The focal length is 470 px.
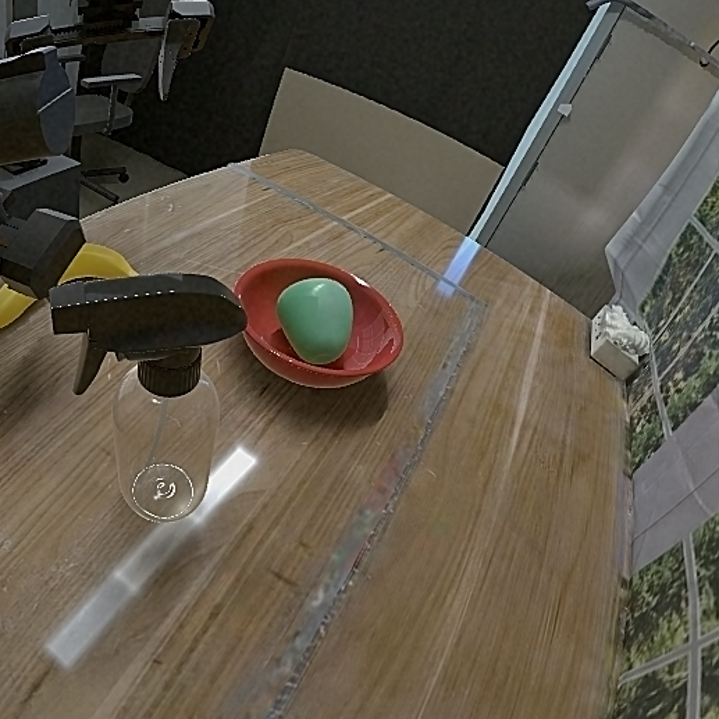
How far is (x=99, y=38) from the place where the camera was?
30.6 cm

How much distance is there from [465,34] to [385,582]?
6.364 ft

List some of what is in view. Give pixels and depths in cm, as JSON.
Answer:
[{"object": "white box", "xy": [605, 356], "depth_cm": 67.0}, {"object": "green apple", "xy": [302, 317], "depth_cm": 40.1}, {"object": "crumpled tissue", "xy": [639, 344], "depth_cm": 65.4}, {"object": "spray bottle", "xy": [177, 430], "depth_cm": 21.8}]

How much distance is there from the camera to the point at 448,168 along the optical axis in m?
1.846

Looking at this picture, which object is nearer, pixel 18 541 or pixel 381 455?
pixel 18 541

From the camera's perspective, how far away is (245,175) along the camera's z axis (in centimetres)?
70.5

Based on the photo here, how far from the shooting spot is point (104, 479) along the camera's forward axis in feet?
0.947

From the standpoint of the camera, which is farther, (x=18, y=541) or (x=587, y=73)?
(x=587, y=73)

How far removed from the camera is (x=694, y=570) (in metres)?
0.303

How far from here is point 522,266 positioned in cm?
198.7

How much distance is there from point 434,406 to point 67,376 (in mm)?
345

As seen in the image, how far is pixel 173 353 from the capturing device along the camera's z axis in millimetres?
196

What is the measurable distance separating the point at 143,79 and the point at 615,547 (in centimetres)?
233.2

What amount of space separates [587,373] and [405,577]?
475 mm

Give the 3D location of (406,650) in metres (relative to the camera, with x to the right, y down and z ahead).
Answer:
(0.034, 0.199, 0.277)

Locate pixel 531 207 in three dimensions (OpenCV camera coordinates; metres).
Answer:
(0.729, -0.658, 1.840)

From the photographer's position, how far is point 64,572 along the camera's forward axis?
0.760ft

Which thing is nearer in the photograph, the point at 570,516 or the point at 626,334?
the point at 570,516
